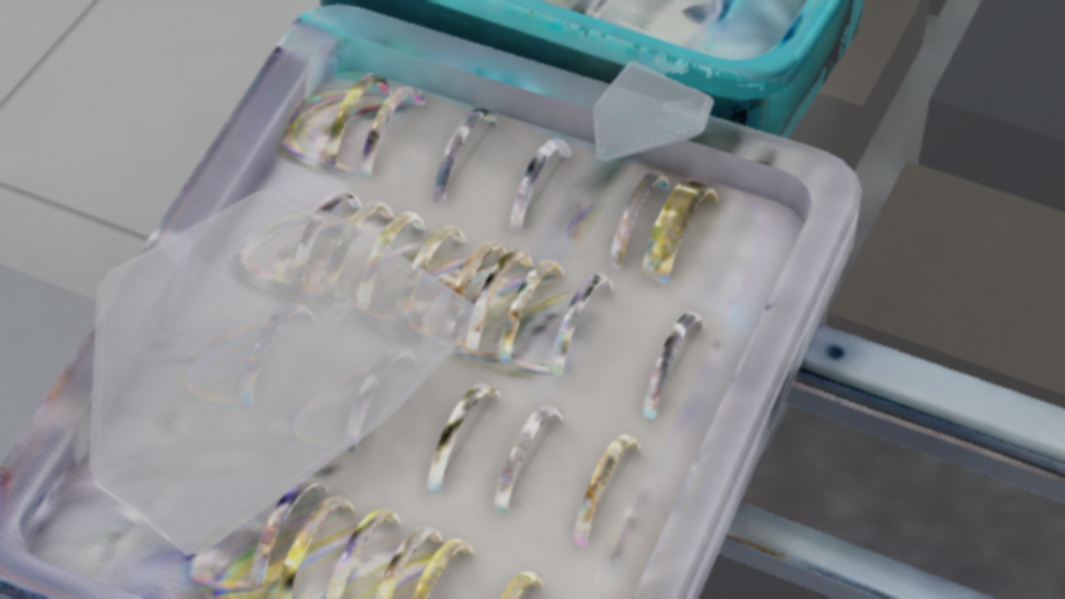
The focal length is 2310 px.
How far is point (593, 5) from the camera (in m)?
1.283
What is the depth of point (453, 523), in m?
1.069
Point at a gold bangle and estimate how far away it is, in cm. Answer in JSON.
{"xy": [599, 471], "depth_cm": 105.7}
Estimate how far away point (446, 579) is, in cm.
104.8
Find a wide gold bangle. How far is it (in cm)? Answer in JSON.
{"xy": [666, 237], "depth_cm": 116.2}
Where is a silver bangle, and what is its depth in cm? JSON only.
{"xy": [658, 383], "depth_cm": 110.3}
